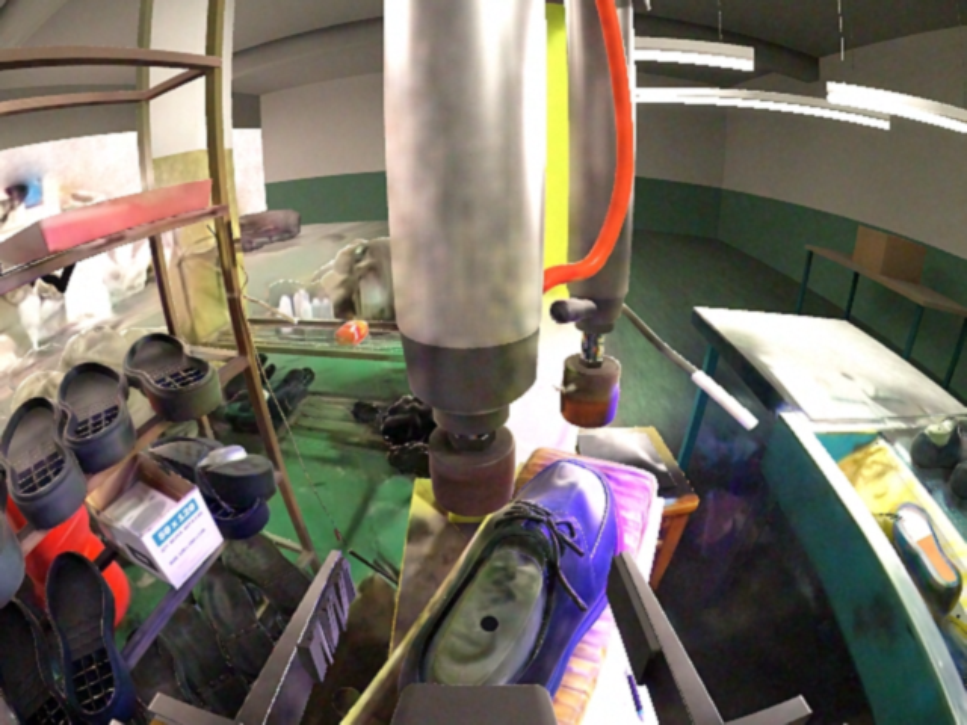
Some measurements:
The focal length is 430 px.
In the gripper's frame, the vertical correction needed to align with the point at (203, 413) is 0.038 m down.
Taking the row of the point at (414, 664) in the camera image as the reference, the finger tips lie above it.
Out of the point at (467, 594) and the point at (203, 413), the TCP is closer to the point at (467, 594).
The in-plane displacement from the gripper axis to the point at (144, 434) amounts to 0.377 m left and 0.053 m down.
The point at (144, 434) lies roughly 0.442 m from the fingertips.
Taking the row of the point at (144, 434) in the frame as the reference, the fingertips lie below it.
